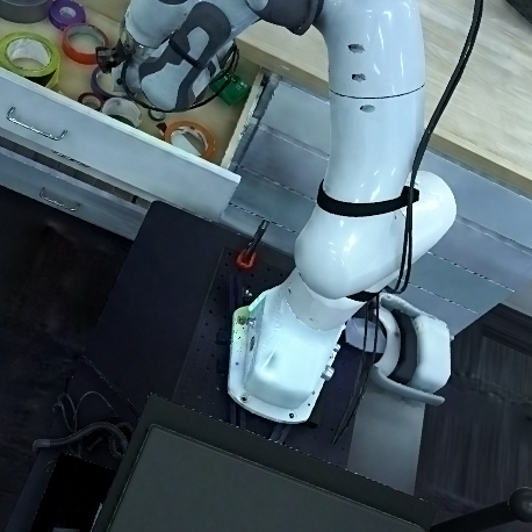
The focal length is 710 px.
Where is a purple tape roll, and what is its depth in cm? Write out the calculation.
Pixel: (73, 6)
Edges: (49, 15), (85, 15)
Apparent size = 85 - 49 = 36 px
True size ≈ 7.5 cm
Depth = focal length · true size / apparent size = 710 · 7.5 / 36 = 147.9 cm
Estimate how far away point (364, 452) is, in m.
1.20
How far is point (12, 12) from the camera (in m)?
1.41
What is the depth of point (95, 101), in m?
1.40
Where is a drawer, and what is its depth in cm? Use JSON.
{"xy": [461, 290], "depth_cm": 187.1}
